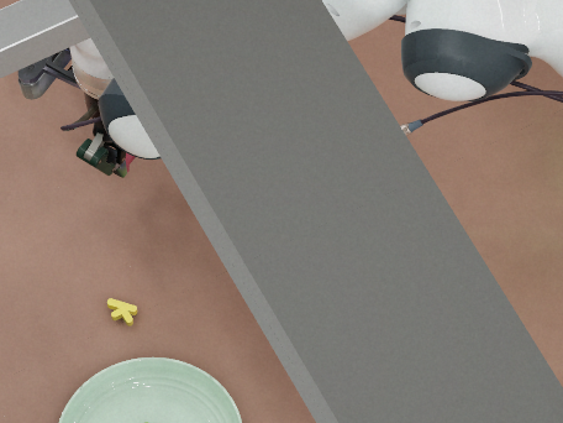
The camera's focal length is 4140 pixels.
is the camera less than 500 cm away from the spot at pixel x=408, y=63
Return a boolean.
True
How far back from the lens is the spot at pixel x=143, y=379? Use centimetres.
441 cm or so.
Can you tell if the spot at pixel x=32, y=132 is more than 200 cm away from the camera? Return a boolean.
True
